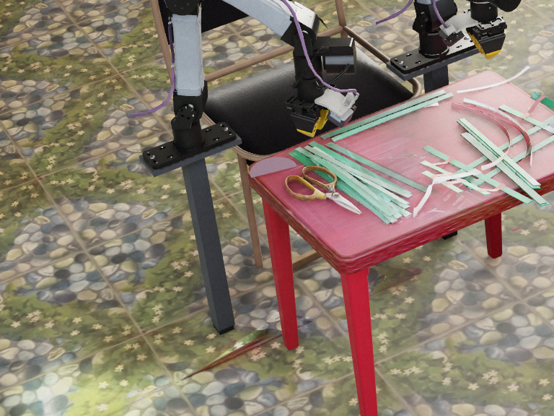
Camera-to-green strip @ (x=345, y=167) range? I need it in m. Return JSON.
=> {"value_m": 3.1}
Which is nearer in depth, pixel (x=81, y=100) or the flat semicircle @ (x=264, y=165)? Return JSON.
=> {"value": "flat semicircle @ (x=264, y=165)"}
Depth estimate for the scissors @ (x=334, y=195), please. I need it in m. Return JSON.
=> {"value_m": 3.0}
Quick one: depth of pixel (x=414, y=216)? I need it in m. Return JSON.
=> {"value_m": 2.9}
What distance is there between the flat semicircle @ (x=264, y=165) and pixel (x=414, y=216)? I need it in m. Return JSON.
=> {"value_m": 0.4}
